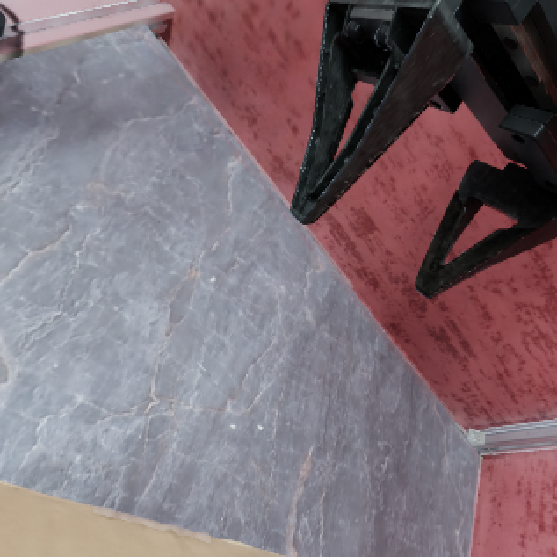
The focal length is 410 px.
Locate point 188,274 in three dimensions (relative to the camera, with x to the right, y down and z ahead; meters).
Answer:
(-0.080, 0.005, 0.373)

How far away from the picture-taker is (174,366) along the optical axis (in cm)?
32.3

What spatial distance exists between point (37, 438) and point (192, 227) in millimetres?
224

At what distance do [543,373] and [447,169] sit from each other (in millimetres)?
318

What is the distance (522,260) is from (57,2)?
52.6 centimetres

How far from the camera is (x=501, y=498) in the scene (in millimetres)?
554

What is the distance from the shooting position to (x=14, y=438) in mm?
232

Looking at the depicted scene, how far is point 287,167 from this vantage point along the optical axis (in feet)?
1.827

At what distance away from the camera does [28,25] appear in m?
0.385

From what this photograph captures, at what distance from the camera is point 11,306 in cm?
26.7

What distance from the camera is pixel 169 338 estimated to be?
33.1 cm

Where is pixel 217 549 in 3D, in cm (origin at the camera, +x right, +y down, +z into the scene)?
(-2.0, 9.0, 11.9)

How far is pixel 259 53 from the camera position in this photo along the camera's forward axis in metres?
0.501

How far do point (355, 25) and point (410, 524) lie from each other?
473 mm

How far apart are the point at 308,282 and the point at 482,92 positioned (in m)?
0.314

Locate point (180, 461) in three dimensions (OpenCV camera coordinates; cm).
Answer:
(-7.5, 14.3, 28.9)

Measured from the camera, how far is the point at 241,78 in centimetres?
52.4
